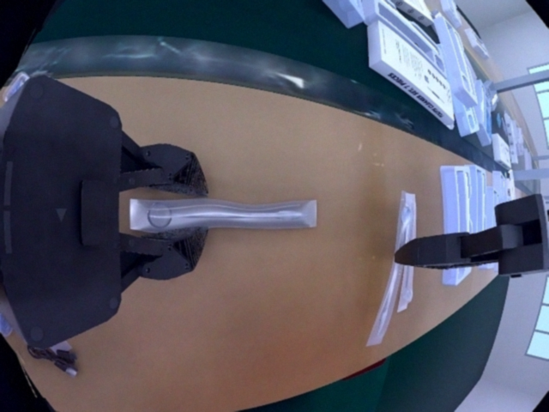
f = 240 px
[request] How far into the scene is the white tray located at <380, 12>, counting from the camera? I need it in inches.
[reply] Somewhere near 12.3in.
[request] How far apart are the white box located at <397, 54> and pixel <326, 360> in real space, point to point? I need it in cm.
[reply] approx 47.4cm
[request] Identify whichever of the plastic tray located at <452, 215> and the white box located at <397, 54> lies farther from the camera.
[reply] The plastic tray is more distant.
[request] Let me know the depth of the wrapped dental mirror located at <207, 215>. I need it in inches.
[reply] The camera is 8.0in from the wrapped dental mirror located at <207, 215>.
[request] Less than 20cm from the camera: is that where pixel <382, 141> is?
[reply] no
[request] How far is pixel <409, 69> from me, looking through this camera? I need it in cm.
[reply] Roughly 31.3cm from the viewpoint.
